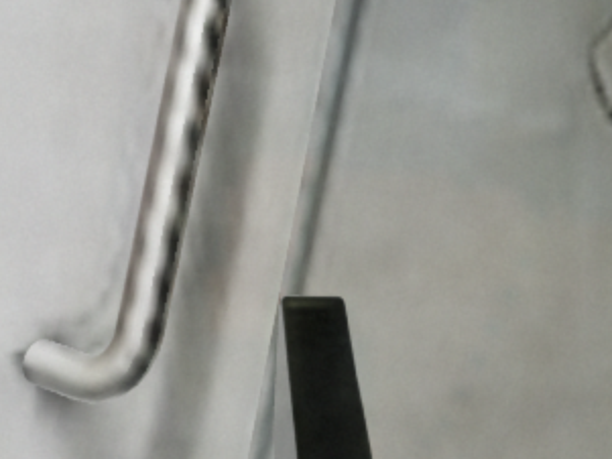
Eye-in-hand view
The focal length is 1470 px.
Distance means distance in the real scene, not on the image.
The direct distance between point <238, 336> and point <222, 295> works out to 0.5 in.
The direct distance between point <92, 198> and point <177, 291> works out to 1.4 in.
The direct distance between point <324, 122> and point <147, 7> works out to 2.9 in.
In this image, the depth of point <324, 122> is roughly 13.2 in.
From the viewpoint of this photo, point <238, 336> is 12.5 in away.
